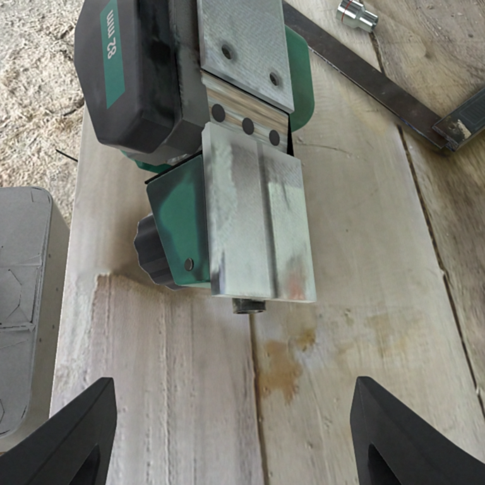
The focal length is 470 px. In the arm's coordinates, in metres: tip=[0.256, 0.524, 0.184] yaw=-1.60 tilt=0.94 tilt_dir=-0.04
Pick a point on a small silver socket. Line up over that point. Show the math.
Small silver socket: pixel (355, 16)
Where the gripper would land: (223, 453)
Error right in the image ≈ 0.115 m
Error up in the image ≈ 0.387 m
Image right, in the arm's axes = (cos(yaw), sin(yaw)) = (cos(-1.60), sin(-1.60)) = (-0.029, -1.000)
Image up, in the arm's axes = (-sin(yaw), cos(yaw)) = (1.000, -0.029)
Move = error right · image right + error up · image up = 0.115 · (-0.029, -1.000) + 0.387 · (1.000, -0.029) = (0.384, -0.126) m
New position = tip + move = (0.256, 0.524) + (0.384, -0.126) = (0.640, 0.398) m
Length of the move = √(0.384² + (-0.126)²) = 0.404 m
Lined up before the move (within 0.02 m)? 0.404 ≥ 0.02, so no
